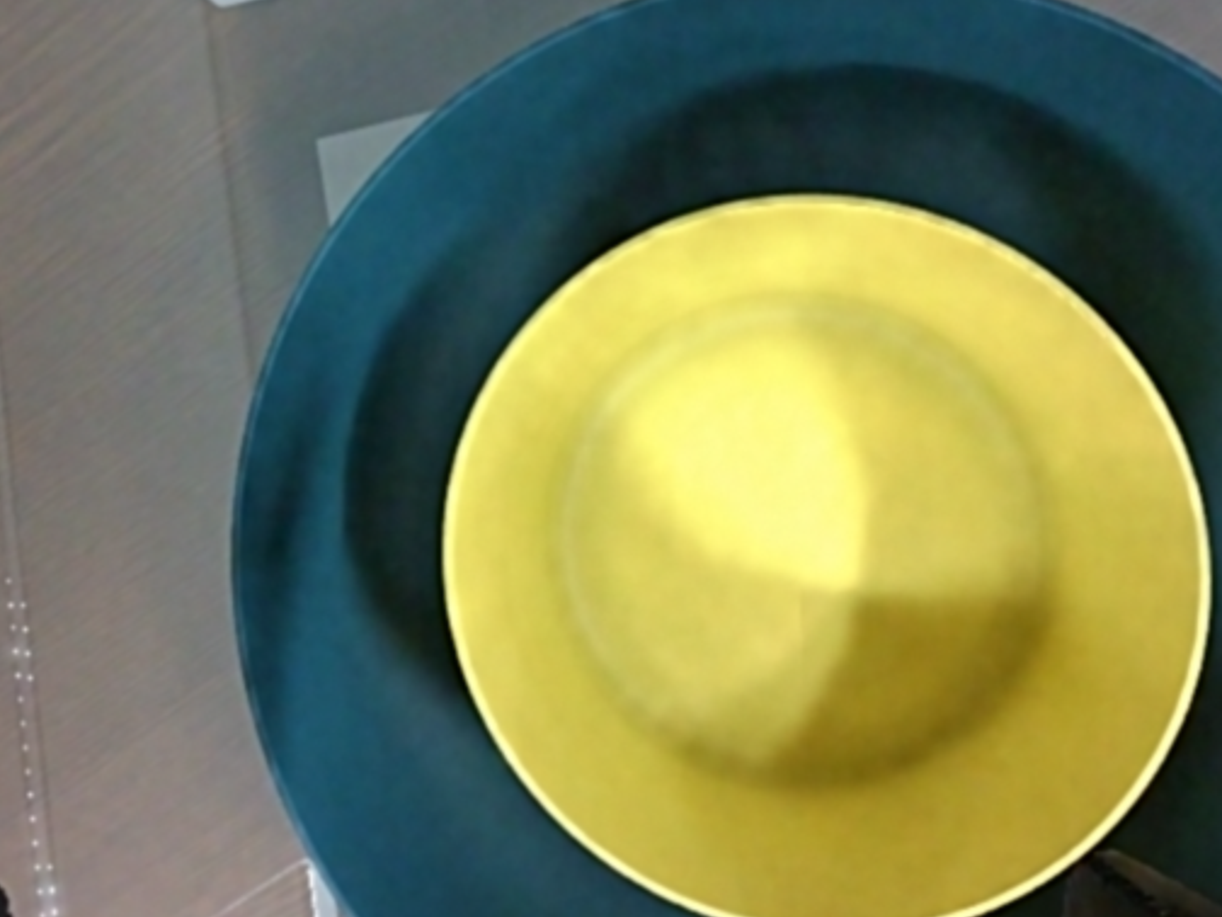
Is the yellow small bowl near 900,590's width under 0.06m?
nope
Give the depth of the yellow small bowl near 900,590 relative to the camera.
0.218m
